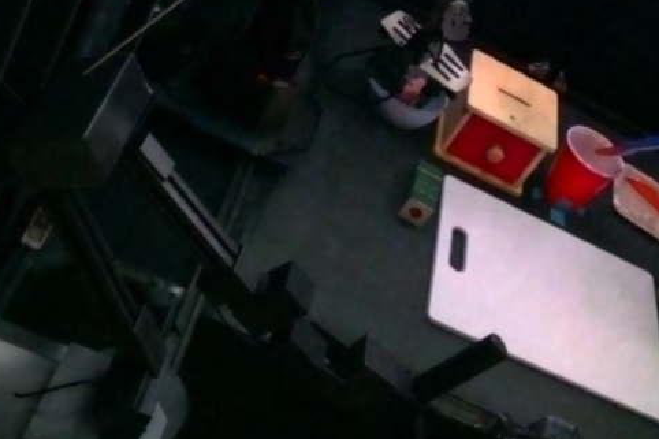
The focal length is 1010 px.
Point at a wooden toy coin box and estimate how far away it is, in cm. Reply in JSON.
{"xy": [469, 127], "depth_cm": 144.4}
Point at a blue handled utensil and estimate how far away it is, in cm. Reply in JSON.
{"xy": [628, 149], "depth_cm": 143.7}
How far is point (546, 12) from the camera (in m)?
1.71
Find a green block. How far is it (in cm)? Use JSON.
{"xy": [416, 214], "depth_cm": 132.3}
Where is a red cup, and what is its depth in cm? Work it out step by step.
Position in the image: (569, 186)
Endpoints: (548, 202), (606, 140)
Span in the image = √((606 − 548)² + (202 − 140)²) = 85 px
True span ≈ 13.2 cm
Distance = focal length × true span ÷ span in the image = 1010 × 13.2 ÷ 85 = 156.8 cm
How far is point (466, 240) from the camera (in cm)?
135.7
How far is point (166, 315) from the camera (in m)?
0.84
